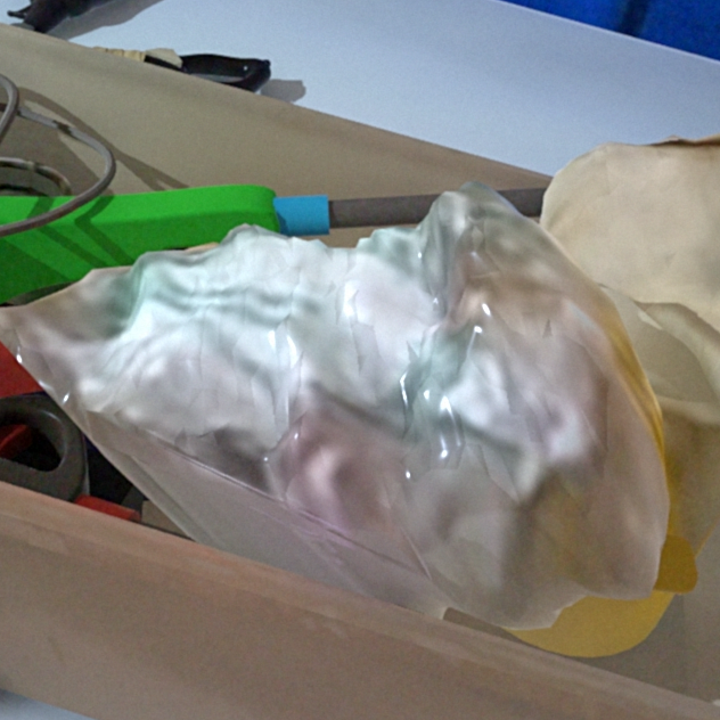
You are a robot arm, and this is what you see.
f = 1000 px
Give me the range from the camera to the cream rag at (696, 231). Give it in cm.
around 24.7 cm
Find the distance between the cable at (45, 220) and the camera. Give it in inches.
around 11.2 in
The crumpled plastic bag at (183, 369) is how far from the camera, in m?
around 0.188 m
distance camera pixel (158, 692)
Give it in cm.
around 22.4 cm
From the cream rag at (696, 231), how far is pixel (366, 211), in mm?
around 98 mm
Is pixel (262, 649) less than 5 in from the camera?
no
